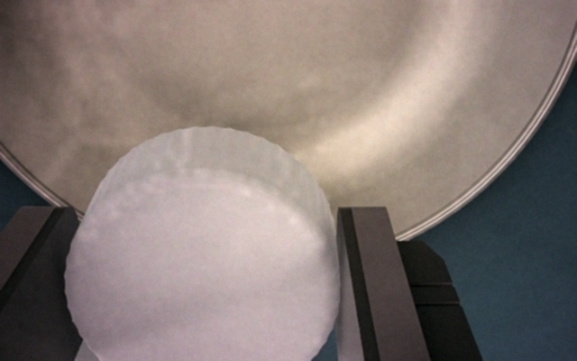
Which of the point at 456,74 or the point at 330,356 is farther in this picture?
the point at 330,356

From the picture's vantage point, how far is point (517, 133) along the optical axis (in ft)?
0.485

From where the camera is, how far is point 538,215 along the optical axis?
0.170m

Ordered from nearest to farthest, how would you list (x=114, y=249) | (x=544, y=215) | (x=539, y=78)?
(x=114, y=249) < (x=539, y=78) < (x=544, y=215)

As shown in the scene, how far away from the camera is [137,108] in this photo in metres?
0.156

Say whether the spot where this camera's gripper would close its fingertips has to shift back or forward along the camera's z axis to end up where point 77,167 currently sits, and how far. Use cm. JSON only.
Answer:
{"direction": "forward", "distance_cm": 5.4}

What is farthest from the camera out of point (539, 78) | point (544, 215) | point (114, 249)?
point (544, 215)

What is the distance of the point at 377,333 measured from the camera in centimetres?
7.3

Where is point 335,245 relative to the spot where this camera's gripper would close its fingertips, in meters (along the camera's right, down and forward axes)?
(0.019, -0.005, 0.001)

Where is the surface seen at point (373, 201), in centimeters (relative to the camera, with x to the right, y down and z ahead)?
(2.0, 0.5, 16.0)

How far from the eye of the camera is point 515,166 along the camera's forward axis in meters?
0.165

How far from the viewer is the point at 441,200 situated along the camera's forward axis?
0.156 meters

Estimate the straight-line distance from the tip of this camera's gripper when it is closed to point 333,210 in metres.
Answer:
0.065

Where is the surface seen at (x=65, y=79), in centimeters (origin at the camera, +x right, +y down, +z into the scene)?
(-4.9, -2.2, 15.1)

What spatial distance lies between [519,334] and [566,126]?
60 mm

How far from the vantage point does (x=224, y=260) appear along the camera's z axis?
0.094m

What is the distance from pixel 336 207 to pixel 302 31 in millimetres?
41

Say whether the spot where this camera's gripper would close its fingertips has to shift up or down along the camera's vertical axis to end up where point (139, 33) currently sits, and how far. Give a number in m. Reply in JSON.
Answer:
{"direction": "up", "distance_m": 0.046}

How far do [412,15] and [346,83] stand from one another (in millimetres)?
20

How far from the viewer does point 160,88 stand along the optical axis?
154 mm

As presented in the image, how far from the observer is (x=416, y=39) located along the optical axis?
0.149 m

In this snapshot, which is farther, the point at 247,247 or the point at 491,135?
the point at 491,135

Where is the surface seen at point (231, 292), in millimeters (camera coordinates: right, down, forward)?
(-8, 16, 97)

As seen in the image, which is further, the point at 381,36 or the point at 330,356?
the point at 330,356

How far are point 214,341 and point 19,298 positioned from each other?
0.030 metres
